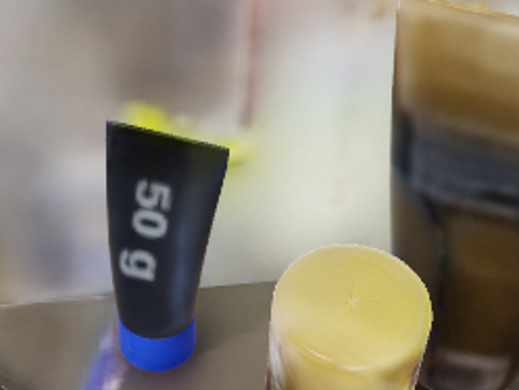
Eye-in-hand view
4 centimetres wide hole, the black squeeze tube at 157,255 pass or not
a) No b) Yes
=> b
